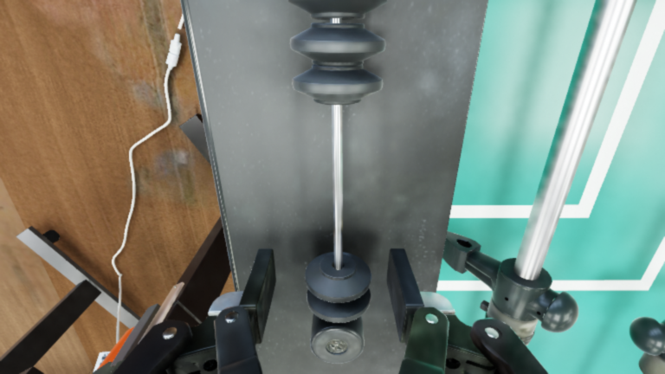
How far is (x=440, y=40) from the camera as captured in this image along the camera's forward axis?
4.82 inches

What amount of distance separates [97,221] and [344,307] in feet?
4.434

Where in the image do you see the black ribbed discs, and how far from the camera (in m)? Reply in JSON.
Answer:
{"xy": [353, 279], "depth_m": 0.141}

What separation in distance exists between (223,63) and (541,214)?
20.0 centimetres

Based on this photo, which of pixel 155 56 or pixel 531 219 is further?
pixel 155 56

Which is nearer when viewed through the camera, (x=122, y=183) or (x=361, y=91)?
(x=361, y=91)

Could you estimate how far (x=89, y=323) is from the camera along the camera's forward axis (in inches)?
54.88

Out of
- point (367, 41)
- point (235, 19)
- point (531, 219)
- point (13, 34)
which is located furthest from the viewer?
point (13, 34)

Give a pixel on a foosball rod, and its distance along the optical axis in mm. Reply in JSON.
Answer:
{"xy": [602, 39], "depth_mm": 152}

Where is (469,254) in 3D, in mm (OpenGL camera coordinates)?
(112, -55, -254)

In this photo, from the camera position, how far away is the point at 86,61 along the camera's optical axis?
3.042 ft

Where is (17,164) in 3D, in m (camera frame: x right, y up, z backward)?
(-1.077, 0.079, -1.069)

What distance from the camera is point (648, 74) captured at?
23.6 centimetres

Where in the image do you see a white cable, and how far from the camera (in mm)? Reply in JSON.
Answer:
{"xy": [175, 53], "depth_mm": 897}

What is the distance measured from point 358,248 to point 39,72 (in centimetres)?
124.4

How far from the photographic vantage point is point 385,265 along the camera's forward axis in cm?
17.1

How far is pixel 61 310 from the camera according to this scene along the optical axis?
1.090m

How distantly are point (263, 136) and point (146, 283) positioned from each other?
4.698 ft

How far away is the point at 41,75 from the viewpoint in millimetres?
945

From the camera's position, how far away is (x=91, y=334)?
4.674ft
